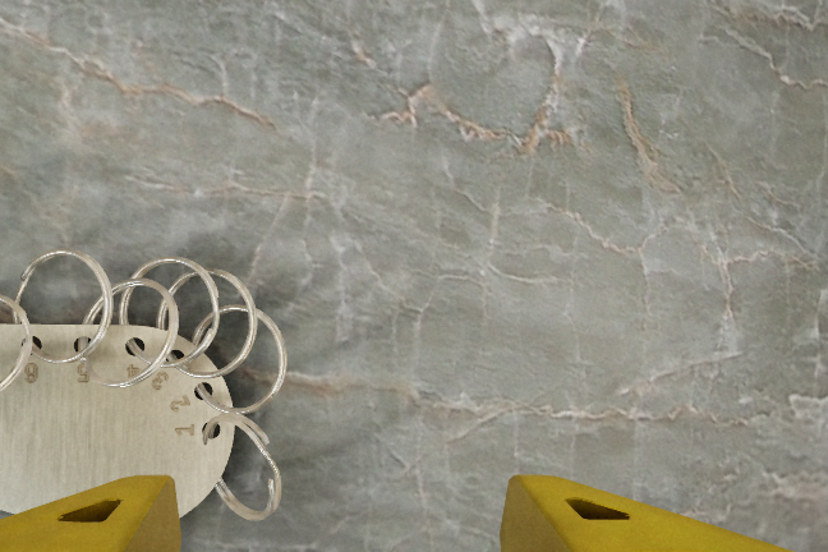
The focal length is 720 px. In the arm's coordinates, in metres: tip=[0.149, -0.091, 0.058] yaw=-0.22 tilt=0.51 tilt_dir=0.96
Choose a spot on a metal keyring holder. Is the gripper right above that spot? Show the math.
Metal keyring holder: at (147, 412)
Spot straight below the gripper: (269, 401)
Error right in the picture ≈ -0.025 m
Error up in the picture ≈ -0.001 m
Picture right, in the arm's axes = (cos(yaw), sin(yaw)) = (cos(-0.22), sin(-0.22)) = (0.976, -0.218)
Picture up, in the arm's axes = (-sin(yaw), cos(yaw)) = (0.218, 0.976)
Move = error right * picture right + error up * picture up = -0.025 * (0.976, -0.218) + (-0.001) * (0.218, 0.976) = (-0.025, 0.004) m
Goal = tip + move = (0.149, -0.091) + (-0.025, 0.004) = (0.124, -0.087) m
Distance to move = sqrt((-0.025)^2 + 0.004^2) = 0.025 m
Lined up (within 0.02 m)? 0.025 >= 0.02, so no
